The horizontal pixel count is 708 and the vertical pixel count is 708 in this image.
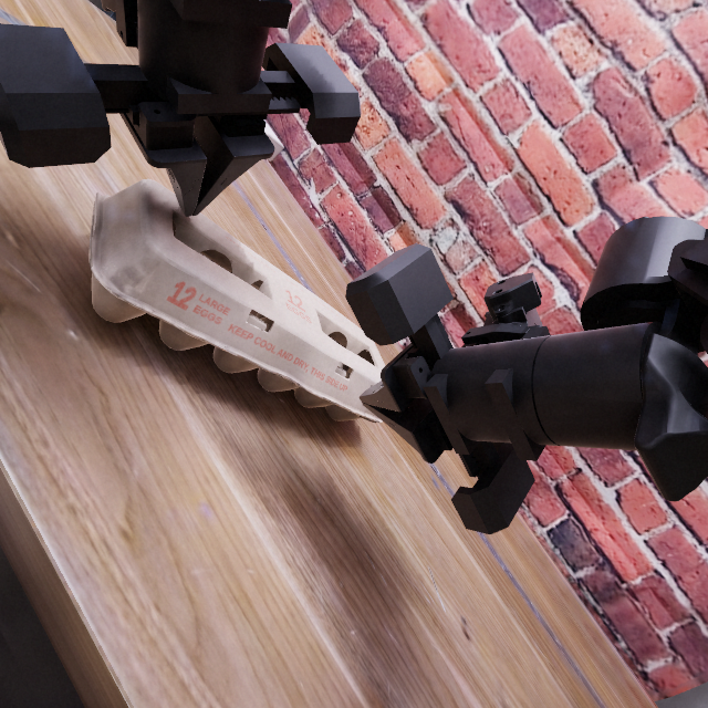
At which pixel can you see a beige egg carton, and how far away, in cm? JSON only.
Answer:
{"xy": [297, 324], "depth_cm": 34.1}

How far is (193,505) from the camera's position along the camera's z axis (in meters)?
0.251

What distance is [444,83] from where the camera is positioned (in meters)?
0.824

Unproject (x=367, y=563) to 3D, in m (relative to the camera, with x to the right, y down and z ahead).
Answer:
(0.011, 0.165, 0.350)

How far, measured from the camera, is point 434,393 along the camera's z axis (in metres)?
0.250

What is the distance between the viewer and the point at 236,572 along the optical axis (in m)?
0.246

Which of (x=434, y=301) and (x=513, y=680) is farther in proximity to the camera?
(x=513, y=680)

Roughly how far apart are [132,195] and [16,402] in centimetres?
14.7

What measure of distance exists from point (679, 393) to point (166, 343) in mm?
293

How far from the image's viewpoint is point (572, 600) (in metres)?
0.759

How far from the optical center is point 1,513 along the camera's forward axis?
0.188m

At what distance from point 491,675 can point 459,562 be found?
108 millimetres

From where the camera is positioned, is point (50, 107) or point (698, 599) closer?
point (50, 107)

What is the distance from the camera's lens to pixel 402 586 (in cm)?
36.9

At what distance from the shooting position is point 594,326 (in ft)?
0.813

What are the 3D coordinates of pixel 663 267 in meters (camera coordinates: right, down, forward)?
(0.148, -0.042, 0.214)

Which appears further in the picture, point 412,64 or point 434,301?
point 412,64

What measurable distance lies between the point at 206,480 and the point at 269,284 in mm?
155
